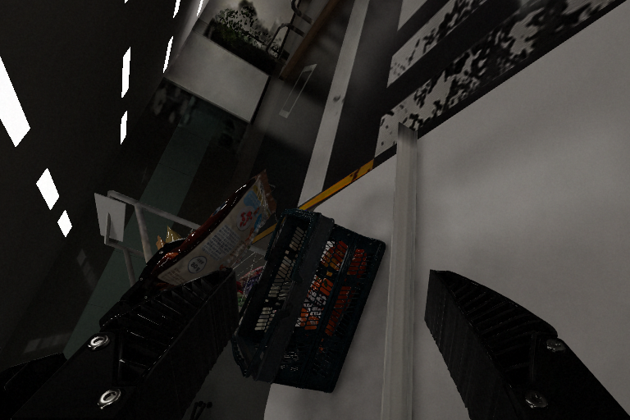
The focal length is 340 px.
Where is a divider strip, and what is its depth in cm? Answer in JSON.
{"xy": [400, 295], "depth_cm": 54.0}
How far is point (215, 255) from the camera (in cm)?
42.3
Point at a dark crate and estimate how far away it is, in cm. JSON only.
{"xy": [334, 357], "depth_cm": 65.9}
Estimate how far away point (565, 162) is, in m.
0.414
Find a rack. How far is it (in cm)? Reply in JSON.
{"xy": [107, 219], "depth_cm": 141.7}
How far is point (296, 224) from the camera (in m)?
0.776
